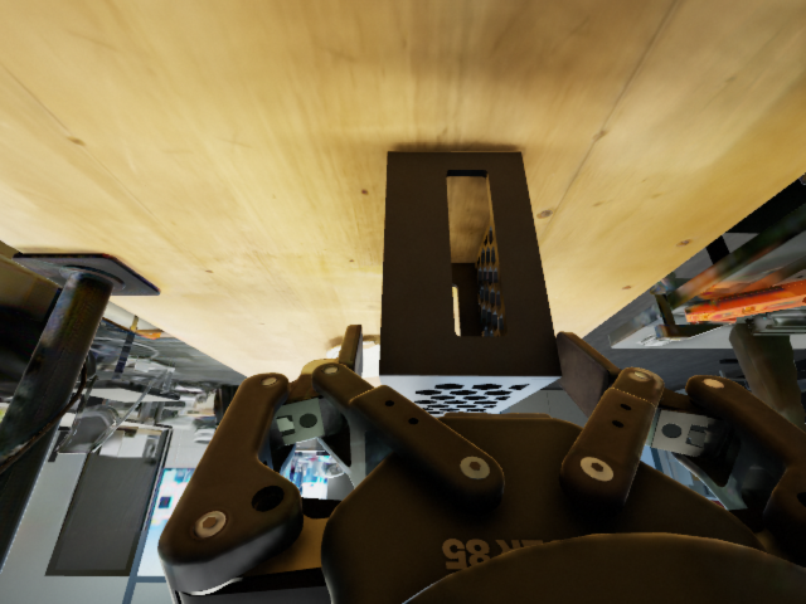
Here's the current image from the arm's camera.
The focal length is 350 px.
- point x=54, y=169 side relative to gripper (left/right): left
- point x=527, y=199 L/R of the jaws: right
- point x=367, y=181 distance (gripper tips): 12.2 centimeters
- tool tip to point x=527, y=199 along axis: 4.0 centimeters
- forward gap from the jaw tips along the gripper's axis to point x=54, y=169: 8.4 centimeters
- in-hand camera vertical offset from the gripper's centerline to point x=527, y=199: up 5.9 centimeters
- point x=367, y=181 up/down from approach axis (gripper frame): up 6.7 centimeters
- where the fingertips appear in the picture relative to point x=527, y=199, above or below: below
